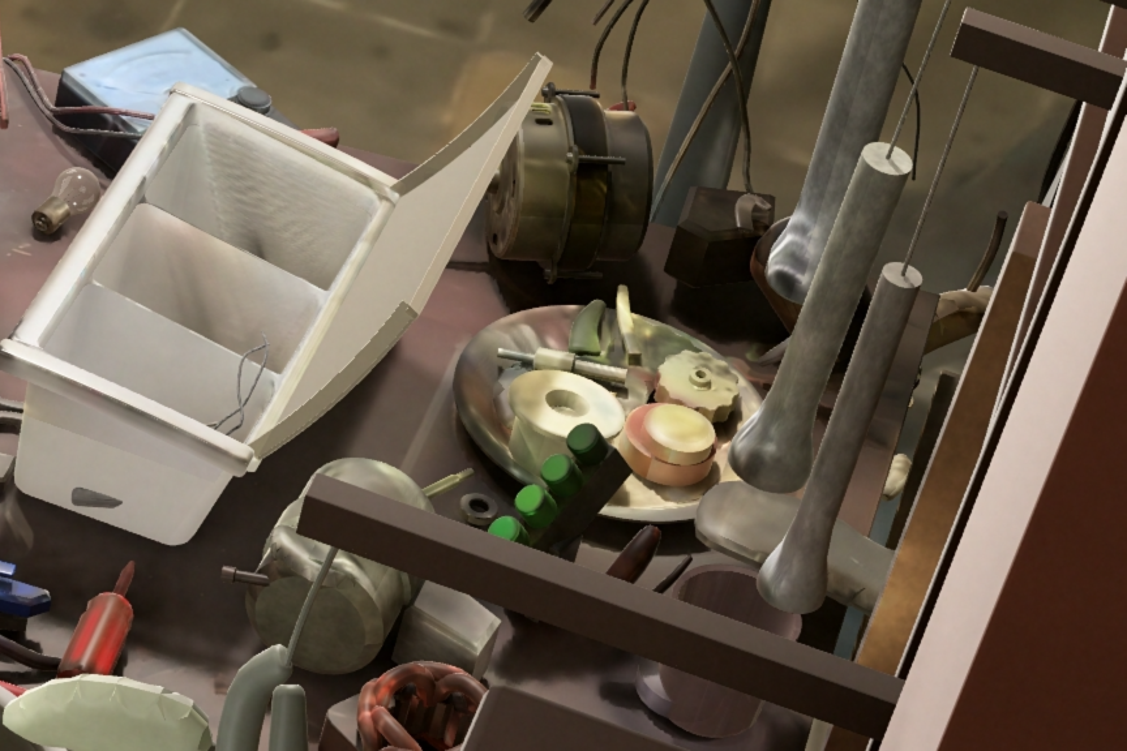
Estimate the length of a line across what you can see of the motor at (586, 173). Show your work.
True size ≈ 9.5 cm
Edges: (539, 264), (620, 110)
Size in the image = √((620 - 539)² + (264 - 110)²) = 174 px
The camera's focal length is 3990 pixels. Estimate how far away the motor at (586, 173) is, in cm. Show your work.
Distance from the camera = focal length · true size / size in the image = 3990 · 9.5 / 174 = 217.8 cm
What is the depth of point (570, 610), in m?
1.337
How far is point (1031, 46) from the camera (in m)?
1.660
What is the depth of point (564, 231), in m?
2.153
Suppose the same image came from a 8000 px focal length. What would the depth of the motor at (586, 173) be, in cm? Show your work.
Distance from the camera = focal length · true size / size in the image = 8000 · 9.5 / 174 = 436.8 cm
